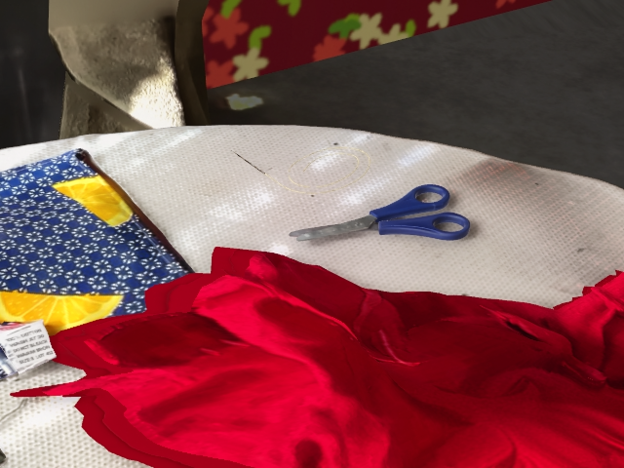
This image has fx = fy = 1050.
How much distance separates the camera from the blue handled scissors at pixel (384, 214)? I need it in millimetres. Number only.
712

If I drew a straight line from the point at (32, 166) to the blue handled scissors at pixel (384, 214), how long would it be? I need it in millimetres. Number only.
255

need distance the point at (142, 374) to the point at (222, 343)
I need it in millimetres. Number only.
49

